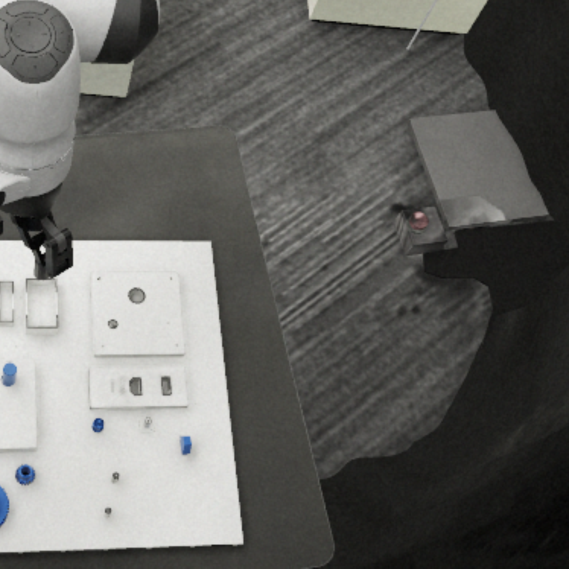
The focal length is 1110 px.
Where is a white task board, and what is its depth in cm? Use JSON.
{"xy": [133, 327], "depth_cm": 135.7}
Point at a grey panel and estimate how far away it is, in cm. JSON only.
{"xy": [469, 158], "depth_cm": 247.1}
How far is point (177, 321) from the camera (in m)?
1.368
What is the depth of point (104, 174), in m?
1.477
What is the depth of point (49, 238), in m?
1.050
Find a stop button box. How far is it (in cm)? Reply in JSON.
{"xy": [411, 224], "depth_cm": 230.5}
